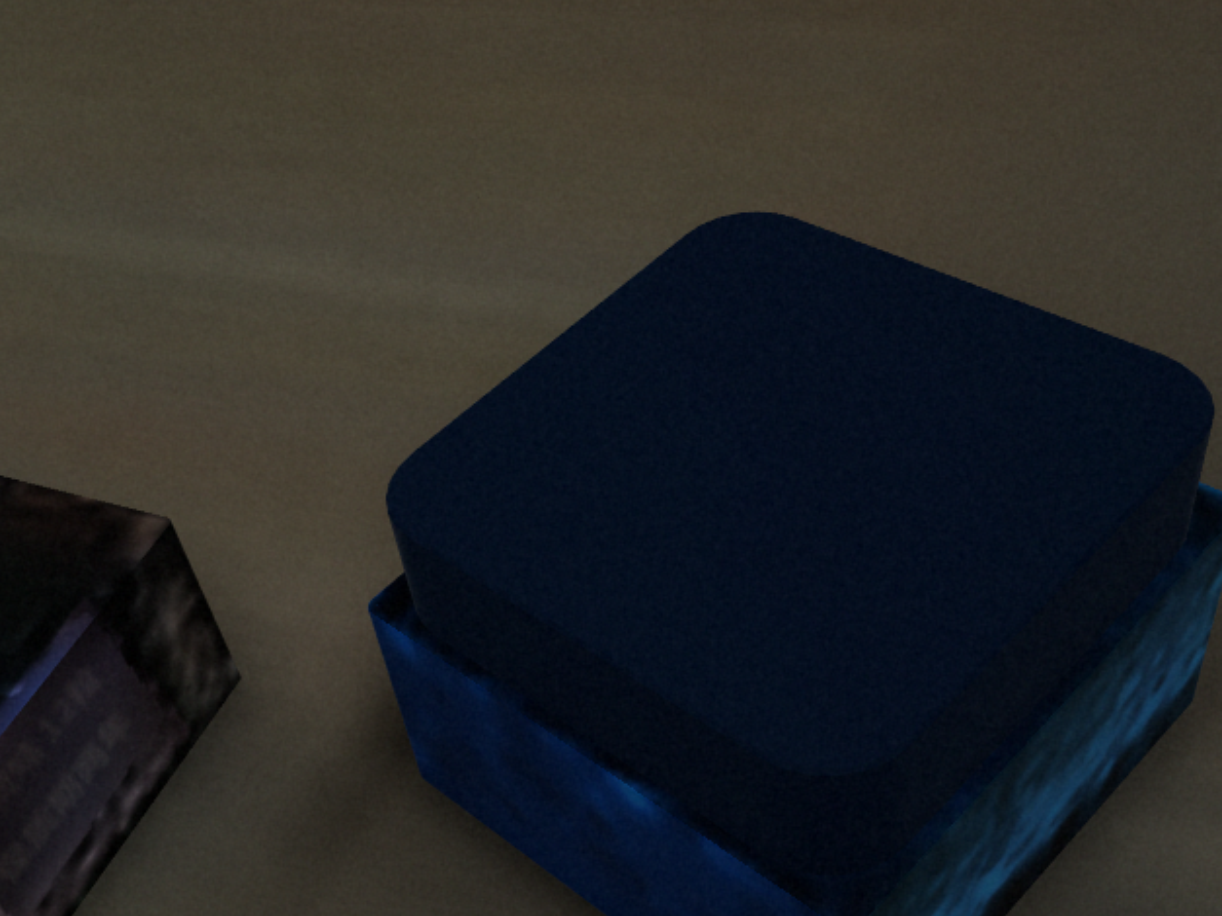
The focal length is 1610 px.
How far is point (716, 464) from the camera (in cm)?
15.4
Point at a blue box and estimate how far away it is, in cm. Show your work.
Pixel: (731, 484)
Endpoints: (568, 886), (1009, 298)
Apparent size = √((1009 - 568)² + (886 - 298)²) = 735 px
Actual size ≈ 7.5 cm
Distance from the camera = focal length × actual size / apparent size = 1610 × 7.5 / 735 = 16.4 cm
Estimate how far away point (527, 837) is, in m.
0.180
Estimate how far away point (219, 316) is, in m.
0.268
